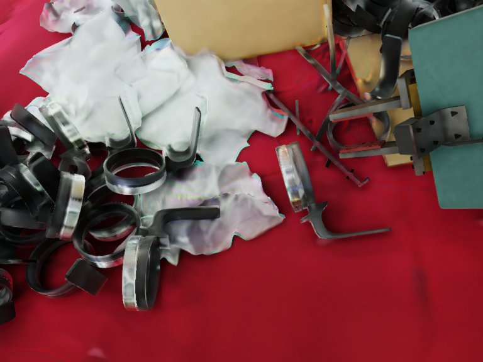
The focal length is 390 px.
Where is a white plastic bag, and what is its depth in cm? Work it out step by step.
Location: (159, 61)
Opposite edges: (134, 88), (180, 56)
Apparent size = √((180 - 134)² + (88 - 56)²) = 56 px
Actual size ≈ 8.2 cm
Distance = focal length × actual size / apparent size = 390 × 8.2 / 56 = 57.1 cm
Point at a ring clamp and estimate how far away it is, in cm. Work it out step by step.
Location: (56, 122)
Opposite edges: (44, 104), (90, 177)
Apparent size = √((90 - 44)² + (177 - 104)²) = 86 px
Actual size ≈ 9.8 cm
Distance = focal length × actual size / apparent size = 390 × 9.8 / 86 = 44.4 cm
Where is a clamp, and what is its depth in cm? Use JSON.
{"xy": [138, 283], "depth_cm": 34.5}
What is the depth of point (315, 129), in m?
0.48
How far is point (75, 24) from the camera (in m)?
0.70
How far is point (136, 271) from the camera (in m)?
0.35
